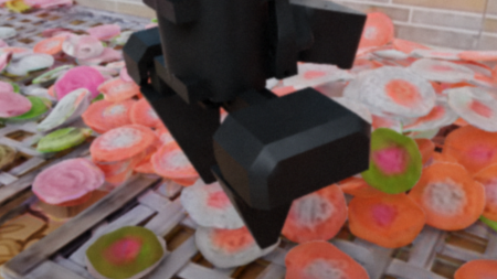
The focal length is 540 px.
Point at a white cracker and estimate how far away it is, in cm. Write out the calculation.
Pixel: (398, 96)
Endpoints: (362, 85), (434, 97)
Apparent span = √((434 - 362)² + (97 - 85)²) = 73 px
Actual span ≈ 6.9 cm
Depth = focal length × actual span / apparent span = 540 × 6.9 / 73 = 51.0 cm
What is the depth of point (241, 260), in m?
0.423
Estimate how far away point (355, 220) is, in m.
0.462
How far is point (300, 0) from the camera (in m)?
0.294
